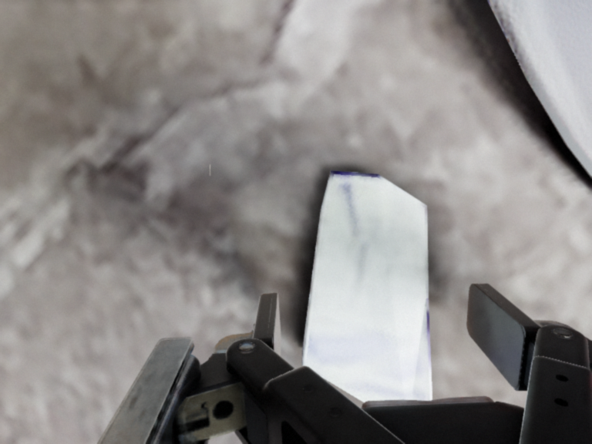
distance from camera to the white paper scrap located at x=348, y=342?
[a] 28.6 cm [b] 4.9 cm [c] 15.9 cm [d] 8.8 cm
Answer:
[c]
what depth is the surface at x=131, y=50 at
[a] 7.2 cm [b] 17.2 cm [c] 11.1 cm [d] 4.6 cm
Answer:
[b]
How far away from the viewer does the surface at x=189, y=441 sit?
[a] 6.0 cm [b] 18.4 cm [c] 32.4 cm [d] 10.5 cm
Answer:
[d]
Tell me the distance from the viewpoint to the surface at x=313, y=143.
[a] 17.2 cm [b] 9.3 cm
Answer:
[a]
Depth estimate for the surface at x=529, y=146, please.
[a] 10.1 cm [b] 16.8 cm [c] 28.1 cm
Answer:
[b]
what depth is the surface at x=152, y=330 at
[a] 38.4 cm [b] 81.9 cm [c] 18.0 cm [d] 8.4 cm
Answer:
[c]
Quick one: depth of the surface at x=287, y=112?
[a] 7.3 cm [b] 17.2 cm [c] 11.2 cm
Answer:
[b]
